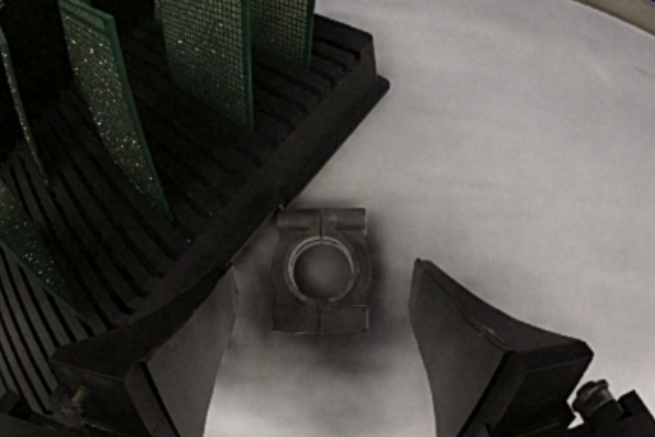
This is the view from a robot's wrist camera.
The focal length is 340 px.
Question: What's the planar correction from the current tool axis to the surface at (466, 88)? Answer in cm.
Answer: 8.3cm right, then 6.9cm up.

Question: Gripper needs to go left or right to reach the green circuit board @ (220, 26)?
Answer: Left.

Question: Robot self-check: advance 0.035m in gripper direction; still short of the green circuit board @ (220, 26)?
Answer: No.

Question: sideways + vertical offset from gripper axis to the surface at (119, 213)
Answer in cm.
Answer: 8.2cm left, then 2.3cm up.

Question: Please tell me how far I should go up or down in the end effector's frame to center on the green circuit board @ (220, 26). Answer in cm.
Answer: 9.2cm up.

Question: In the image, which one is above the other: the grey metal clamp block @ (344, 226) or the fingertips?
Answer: The grey metal clamp block @ (344, 226).

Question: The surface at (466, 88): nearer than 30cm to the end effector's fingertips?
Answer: Yes.

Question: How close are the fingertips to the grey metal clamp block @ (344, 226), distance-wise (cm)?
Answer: Around 2.6cm.

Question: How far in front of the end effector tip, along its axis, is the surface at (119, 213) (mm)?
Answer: Around 7mm.

